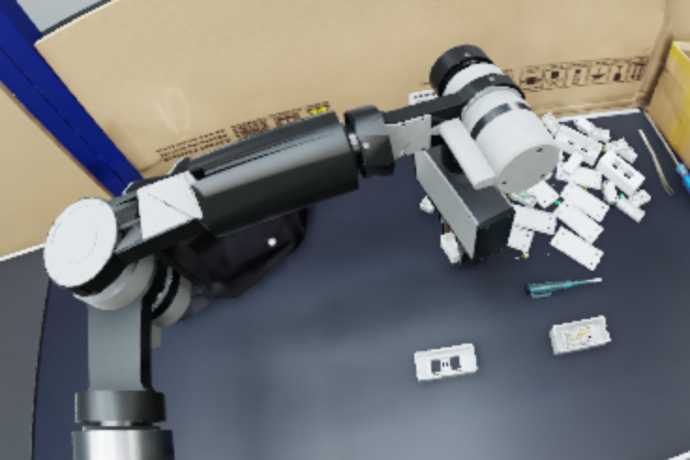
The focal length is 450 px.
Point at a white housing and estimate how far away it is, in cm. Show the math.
Position in the image: (465, 359)
Opposite edges: (416, 367), (473, 357)
Span in the image = sqrt((473 - 416)^2 + (367 - 357)^2) = 58 px
Physical span: about 7.9 cm
Distance = focal length * physical span / span in the image = 450 * 7.9 / 58 = 61.3 cm
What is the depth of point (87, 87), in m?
0.555
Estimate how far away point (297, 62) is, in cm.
59.0
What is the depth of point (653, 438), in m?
0.487
